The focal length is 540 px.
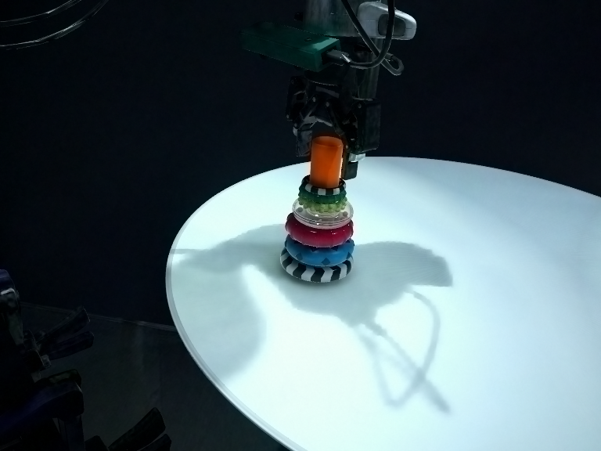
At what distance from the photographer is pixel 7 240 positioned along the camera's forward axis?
2.23 meters

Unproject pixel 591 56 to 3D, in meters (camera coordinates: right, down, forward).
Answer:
(0.849, -0.492, 1.571)

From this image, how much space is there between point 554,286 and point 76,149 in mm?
1741

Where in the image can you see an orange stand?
(329, 171)

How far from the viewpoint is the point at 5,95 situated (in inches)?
76.36

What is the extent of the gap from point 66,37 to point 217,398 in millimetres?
1364

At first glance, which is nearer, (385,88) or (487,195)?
(487,195)

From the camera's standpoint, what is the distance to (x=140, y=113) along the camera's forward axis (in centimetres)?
188.3

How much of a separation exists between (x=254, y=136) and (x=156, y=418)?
1373mm

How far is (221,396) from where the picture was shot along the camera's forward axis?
6.489ft

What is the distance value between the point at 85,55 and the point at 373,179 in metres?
1.24

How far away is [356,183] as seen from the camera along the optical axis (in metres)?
1.07

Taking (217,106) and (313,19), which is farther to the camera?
(217,106)

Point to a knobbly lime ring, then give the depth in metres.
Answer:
(329, 207), 0.703 metres

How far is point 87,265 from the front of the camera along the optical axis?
2.22 meters

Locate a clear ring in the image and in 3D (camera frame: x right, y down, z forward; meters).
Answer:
(313, 219), at (0.017, -0.008, 0.703)

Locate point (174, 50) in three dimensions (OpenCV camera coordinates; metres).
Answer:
(-0.414, -0.573, 1.764)

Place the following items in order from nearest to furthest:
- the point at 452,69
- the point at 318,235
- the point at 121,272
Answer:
the point at 318,235
the point at 452,69
the point at 121,272

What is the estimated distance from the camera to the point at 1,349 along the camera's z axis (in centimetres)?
61.6

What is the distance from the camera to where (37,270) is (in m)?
2.28
